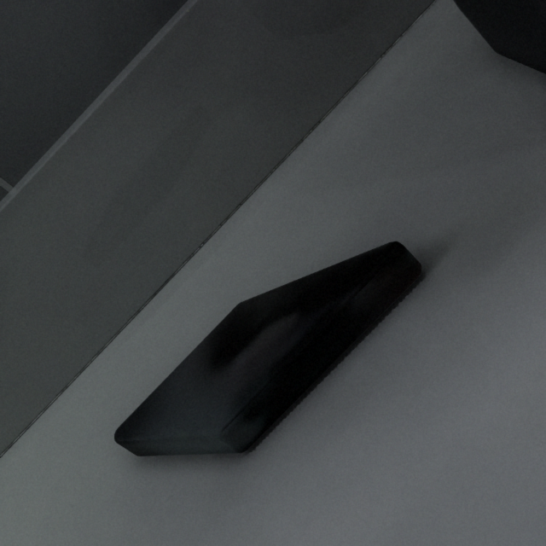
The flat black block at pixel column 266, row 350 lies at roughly 11 inches from the camera.
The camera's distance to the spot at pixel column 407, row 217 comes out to 12 inches.
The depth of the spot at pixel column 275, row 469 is 10 inches.
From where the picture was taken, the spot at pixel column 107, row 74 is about 16 inches away.
